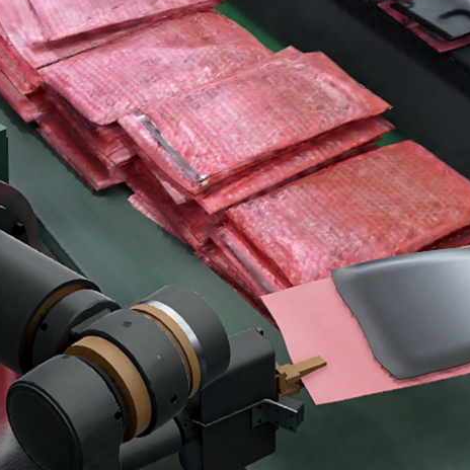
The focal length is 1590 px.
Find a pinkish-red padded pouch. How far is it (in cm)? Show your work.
Location: (265, 104)
Endpoints: (163, 146), (351, 77)
Size in the image = √((351 − 163)² + (146 − 77)²) = 200 px
Physical size ≈ 28.1 cm
Depth = focal length × physical size / size in the image = 1590 × 28.1 / 200 = 223.4 cm
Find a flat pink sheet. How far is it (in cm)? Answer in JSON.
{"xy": [319, 326], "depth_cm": 167.0}
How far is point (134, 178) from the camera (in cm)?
216.3
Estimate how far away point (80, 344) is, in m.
1.193
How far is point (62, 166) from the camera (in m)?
2.221
